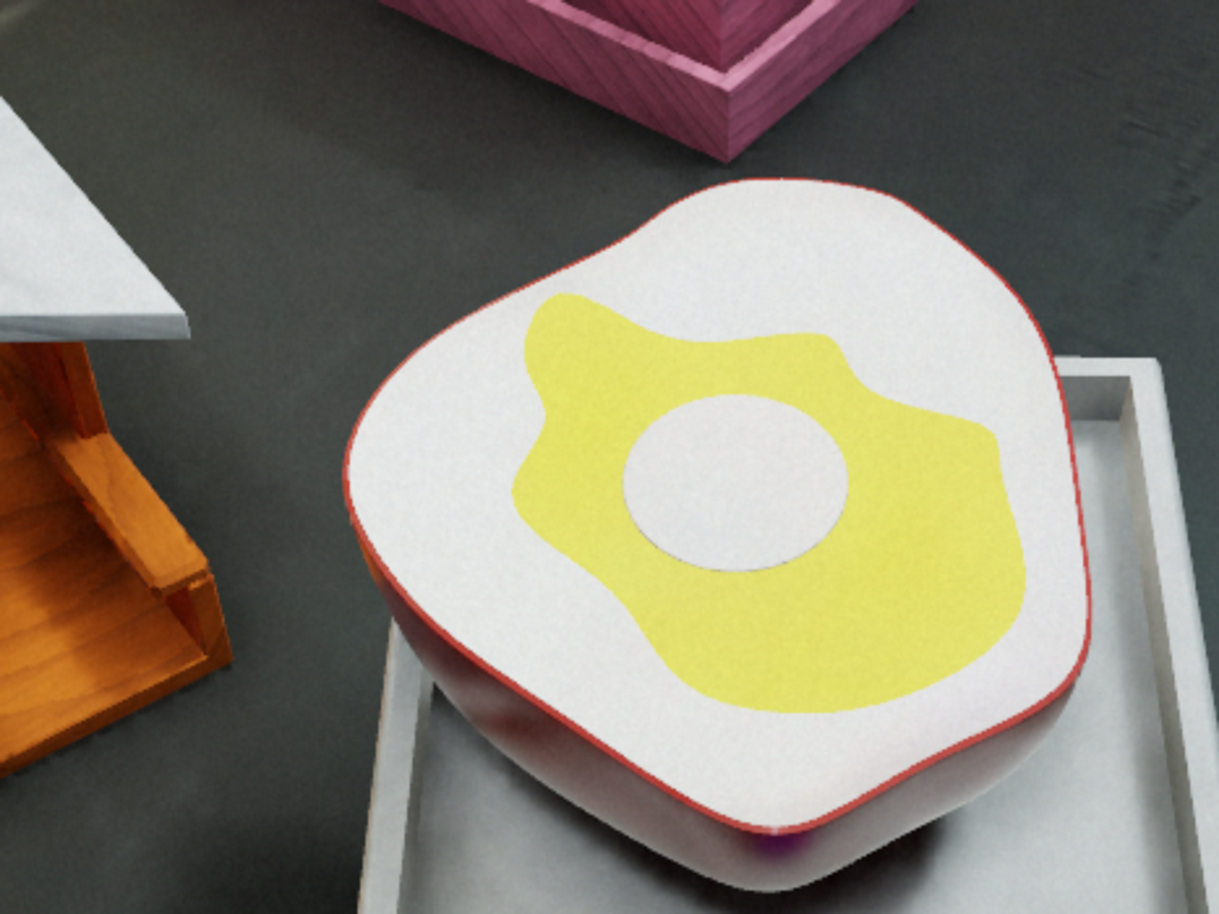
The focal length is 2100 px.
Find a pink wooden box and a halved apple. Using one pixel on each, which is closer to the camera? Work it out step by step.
Pink wooden box: at (693, 100), depth ≈ 27.9 cm
Halved apple: at (862, 534), depth ≈ 14.6 cm
Depths: 14.6 < 27.9
Answer: halved apple
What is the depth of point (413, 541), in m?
0.146
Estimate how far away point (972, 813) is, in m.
0.162
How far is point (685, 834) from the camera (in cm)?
13.8
